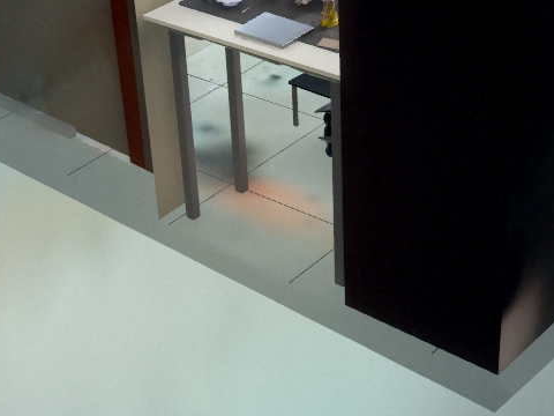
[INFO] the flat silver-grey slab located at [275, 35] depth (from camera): 3.65 meters
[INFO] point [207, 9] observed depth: 3.88 meters
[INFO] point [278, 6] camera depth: 3.87 meters
